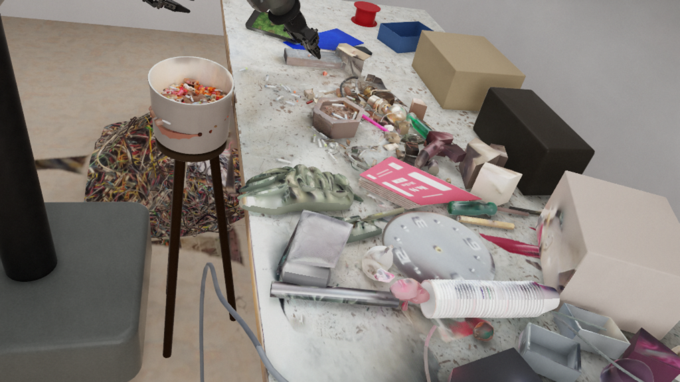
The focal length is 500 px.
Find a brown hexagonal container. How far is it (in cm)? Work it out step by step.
Position in the image: (321, 117)
Endpoints: (313, 108), (358, 126)
Size in the image = √((358 − 313)² + (126 − 108)²) = 48 px
Physical size ≈ 10.4 cm
Distance from the camera = focal length × physical size / size in the image = 500 × 10.4 / 48 = 108.3 cm
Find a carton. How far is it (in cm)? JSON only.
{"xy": [467, 63], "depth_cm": 126.7}
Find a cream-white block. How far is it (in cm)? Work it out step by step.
Position in the image: (489, 182)
Endpoints: (477, 176), (513, 192)
Size in the image = √((513 − 477)² + (192 − 176)²) = 39 px
Physical size ≈ 8.2 cm
Distance from the camera = focal length × physical size / size in the image = 500 × 8.2 / 39 = 105.1 cm
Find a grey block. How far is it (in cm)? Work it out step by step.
Position in the image: (310, 61)
Endpoints: (283, 56), (341, 61)
Size in the image = √((341 − 283)² + (61 − 56)²) = 58 px
Physical size ≈ 15.5 cm
Distance from the camera = focal length × physical size / size in the image = 500 × 15.5 / 58 = 133.6 cm
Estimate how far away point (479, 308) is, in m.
0.722
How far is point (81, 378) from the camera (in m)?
1.349
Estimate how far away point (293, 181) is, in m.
0.877
